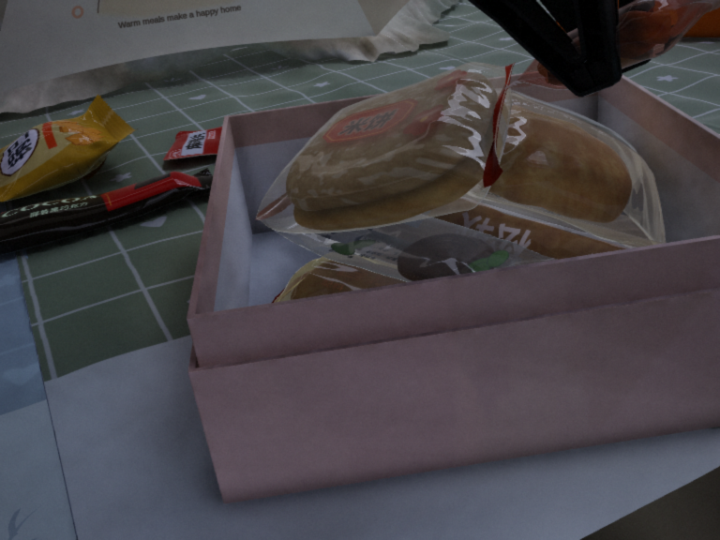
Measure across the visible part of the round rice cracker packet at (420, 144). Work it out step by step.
Physical span ≈ 8.7 cm
Edges: (279, 173), (507, 128)
Span in the image = sqrt((507 - 279)^2 + (173 - 128)^2) = 232 px
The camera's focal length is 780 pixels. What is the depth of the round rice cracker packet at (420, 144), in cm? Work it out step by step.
Distance from the camera = focal length * physical span / span in the image = 780 * 8.7 / 232 = 29.2 cm
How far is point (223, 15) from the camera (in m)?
0.73
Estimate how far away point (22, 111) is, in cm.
69.2
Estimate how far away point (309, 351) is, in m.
0.22
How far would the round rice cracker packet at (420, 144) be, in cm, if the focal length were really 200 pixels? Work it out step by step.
Distance from the camera = focal length * physical span / span in the image = 200 * 8.7 / 232 = 7.5 cm
